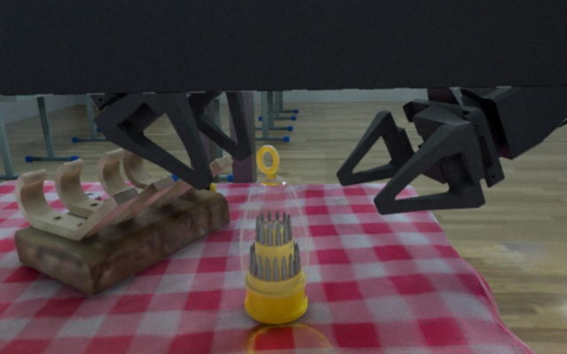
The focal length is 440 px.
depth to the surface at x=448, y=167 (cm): 33.0
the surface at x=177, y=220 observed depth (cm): 46.6
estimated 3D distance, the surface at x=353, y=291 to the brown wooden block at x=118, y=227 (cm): 23.9
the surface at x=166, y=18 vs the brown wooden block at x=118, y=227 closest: surface at x=166, y=18
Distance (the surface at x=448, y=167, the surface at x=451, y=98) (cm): 6.6
